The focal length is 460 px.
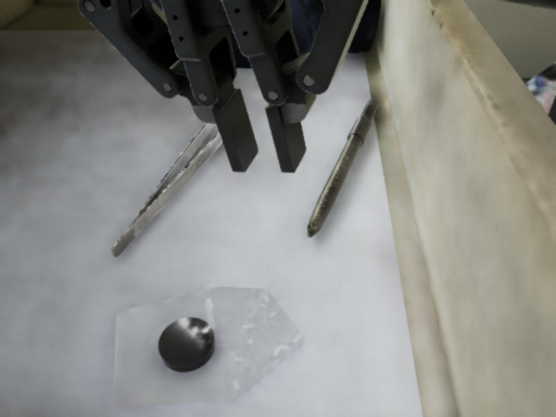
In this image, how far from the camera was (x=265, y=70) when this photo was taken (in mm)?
192

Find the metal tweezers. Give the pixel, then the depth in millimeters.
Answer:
[156, 204], 258 millimeters

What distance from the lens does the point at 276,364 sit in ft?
0.61

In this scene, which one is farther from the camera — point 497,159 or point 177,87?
point 177,87

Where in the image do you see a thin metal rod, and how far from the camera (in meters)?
(348, 151), 0.284 meters

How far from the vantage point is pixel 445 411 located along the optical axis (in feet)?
0.56

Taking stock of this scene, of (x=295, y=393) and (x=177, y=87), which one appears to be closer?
(x=295, y=393)

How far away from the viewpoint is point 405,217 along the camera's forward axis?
0.25 meters

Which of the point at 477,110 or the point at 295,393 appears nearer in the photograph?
the point at 477,110

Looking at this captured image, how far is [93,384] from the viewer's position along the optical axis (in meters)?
0.18

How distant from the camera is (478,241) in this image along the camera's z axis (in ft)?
0.50

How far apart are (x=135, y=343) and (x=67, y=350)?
0.03 m

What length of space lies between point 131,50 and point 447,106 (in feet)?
0.47

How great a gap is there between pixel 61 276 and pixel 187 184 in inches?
3.54

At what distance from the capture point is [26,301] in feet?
0.71

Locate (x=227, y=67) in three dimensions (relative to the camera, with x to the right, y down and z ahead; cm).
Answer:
(-2.5, -6.9, 22.5)

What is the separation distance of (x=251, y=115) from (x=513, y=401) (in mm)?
266

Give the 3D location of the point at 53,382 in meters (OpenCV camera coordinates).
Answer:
(-0.091, 0.071, 0.185)

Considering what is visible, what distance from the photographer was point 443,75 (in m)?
0.20
